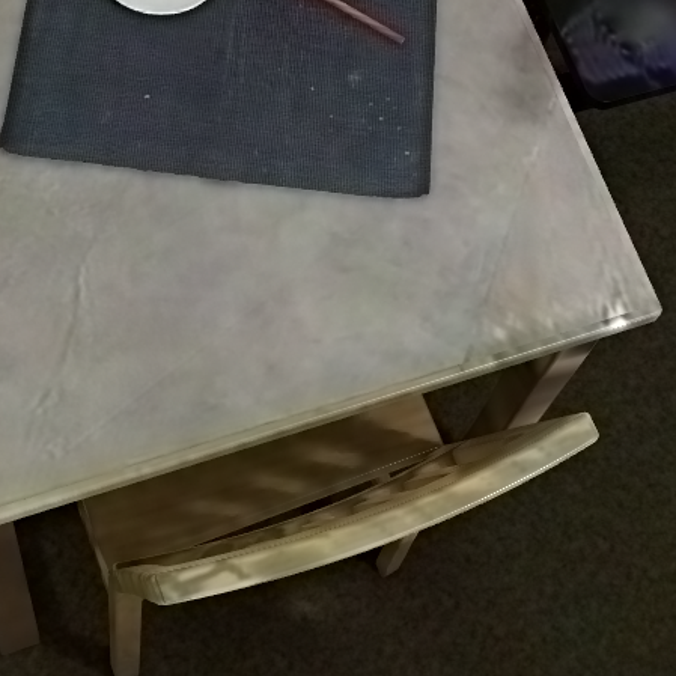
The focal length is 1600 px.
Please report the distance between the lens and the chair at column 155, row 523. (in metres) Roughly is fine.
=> 1.8
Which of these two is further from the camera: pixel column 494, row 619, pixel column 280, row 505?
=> pixel column 494, row 619
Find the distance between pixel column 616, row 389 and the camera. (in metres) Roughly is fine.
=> 2.4
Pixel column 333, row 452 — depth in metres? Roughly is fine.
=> 1.9
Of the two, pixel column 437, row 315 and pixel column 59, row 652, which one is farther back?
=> pixel column 59, row 652
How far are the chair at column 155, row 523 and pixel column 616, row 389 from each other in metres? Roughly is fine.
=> 0.9
